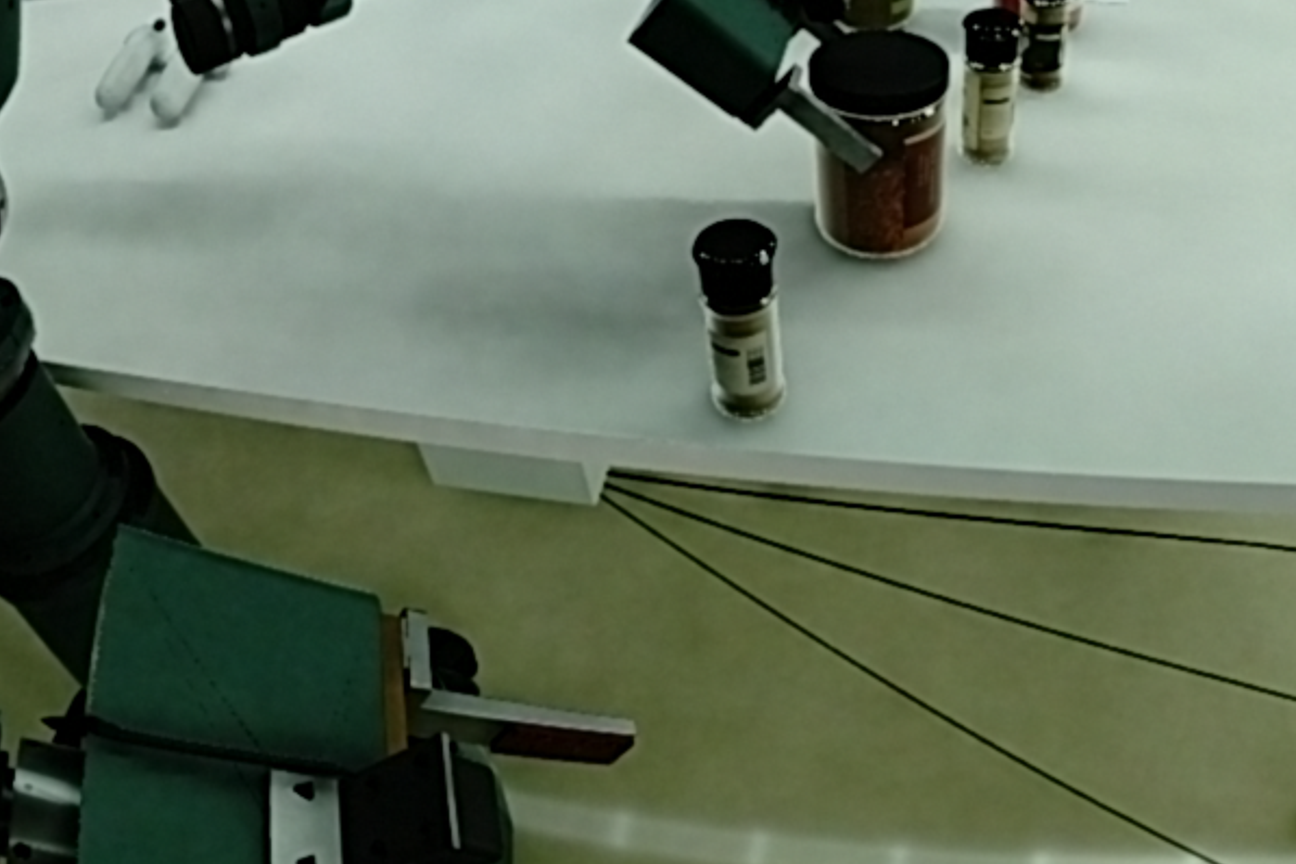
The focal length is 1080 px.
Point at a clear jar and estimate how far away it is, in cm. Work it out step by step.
Position in the image: (869, 220)
Opposite edges: (814, 174), (944, 174)
Size in the image = 944 − 814 = 130 px
Real size ≈ 8.0 cm
Depth = focal length × real size ÷ size in the image = 1080 × 8.0 ÷ 130 = 66.5 cm
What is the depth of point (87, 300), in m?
0.69
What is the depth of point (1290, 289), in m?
0.64
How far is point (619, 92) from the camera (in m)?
0.86
